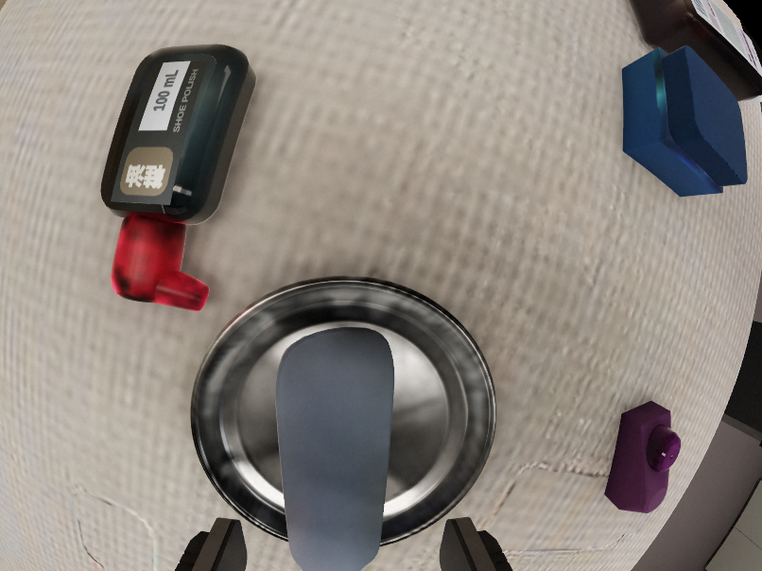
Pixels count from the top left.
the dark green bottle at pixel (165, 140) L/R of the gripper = Left
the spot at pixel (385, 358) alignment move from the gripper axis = 13 millimetres right; 57 millimetres up
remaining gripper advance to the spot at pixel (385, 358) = 20 millimetres
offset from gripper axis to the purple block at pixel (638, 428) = 174 millimetres right and 1 millimetre up
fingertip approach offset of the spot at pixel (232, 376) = 64 millimetres
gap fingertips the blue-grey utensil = 20 millimetres
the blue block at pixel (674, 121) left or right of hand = Right
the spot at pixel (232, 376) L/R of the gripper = Left
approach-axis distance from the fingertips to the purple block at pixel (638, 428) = 51 millimetres
